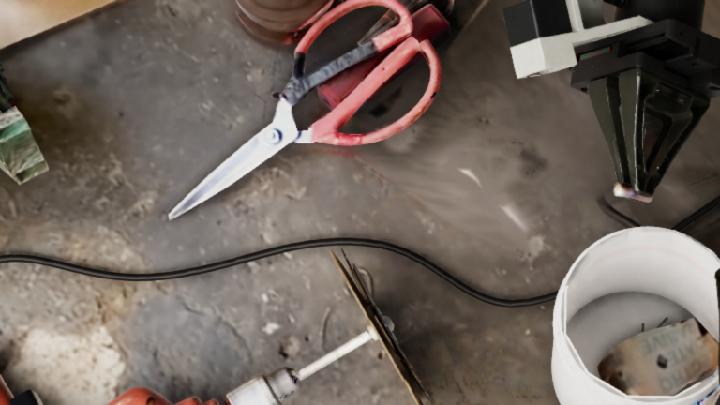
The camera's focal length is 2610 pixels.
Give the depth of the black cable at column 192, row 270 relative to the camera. 1.90 metres
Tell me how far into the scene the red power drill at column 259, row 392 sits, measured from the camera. 1.81 metres
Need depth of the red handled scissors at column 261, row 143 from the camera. 1.91 metres
